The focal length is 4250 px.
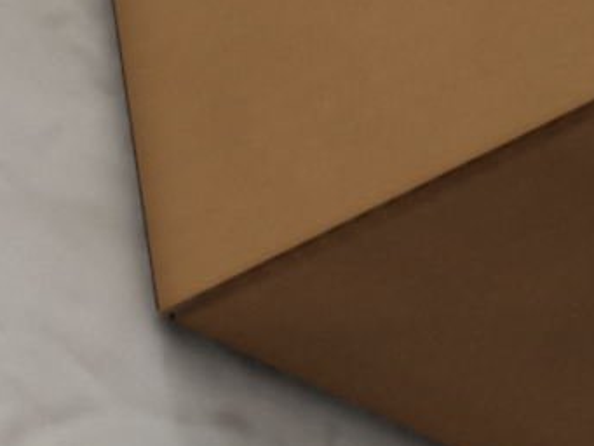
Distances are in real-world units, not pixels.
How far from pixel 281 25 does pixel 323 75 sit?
0.050ft

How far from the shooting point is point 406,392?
2.567 feet

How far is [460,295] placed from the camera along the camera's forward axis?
0.751 metres

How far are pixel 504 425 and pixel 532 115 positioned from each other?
0.111m

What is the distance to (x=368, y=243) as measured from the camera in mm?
728

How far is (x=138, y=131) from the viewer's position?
0.759 metres

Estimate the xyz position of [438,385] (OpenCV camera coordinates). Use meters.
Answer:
(0.026, 0.030, 0.782)

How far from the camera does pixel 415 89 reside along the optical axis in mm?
724

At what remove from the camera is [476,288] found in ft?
2.459

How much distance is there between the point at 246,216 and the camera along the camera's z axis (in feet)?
2.419

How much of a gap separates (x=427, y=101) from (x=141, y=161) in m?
0.062

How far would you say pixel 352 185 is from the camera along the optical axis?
72.5 cm

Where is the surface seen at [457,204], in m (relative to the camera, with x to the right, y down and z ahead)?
(0.027, -0.003, 0.721)

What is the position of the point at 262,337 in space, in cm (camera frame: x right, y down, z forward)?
(-0.6, 2.0, 75.3)

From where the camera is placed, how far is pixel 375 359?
0.768 metres
